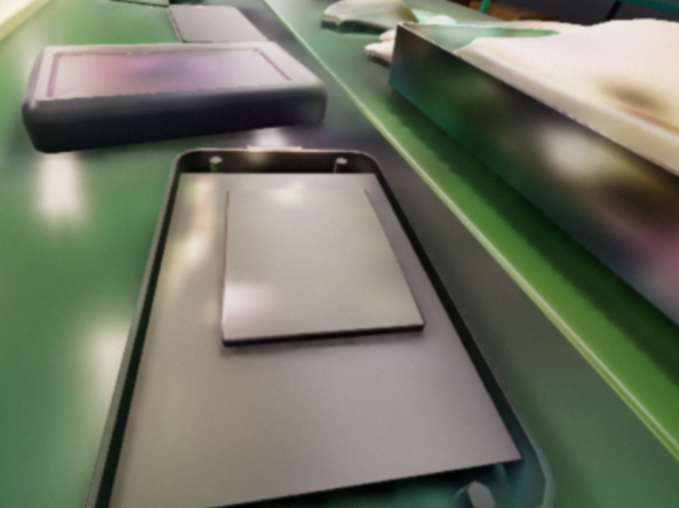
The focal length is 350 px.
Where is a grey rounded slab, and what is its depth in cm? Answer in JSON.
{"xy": [59, 108], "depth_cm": 20.1}
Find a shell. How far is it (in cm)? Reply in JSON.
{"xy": [350, 353], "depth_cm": 11.8}
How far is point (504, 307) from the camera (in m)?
0.157
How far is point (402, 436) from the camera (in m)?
0.100
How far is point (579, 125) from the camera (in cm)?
17.2
